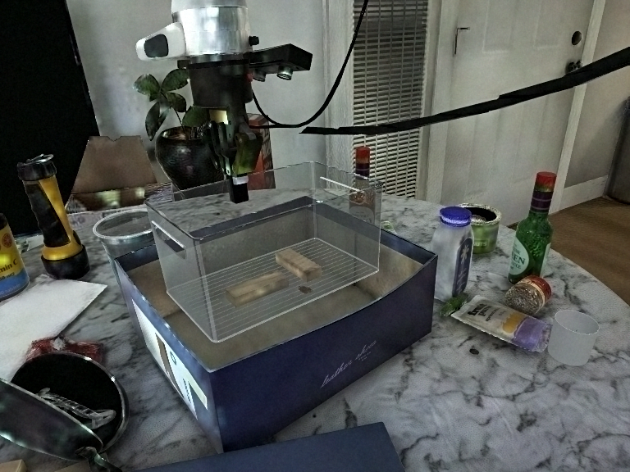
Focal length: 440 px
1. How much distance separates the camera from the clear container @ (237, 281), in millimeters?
456 millimetres
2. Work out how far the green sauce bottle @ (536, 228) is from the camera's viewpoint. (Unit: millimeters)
632 millimetres
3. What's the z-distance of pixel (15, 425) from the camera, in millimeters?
395 millimetres
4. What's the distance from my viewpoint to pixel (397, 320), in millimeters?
510 millimetres
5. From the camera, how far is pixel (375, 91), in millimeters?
1650 millimetres
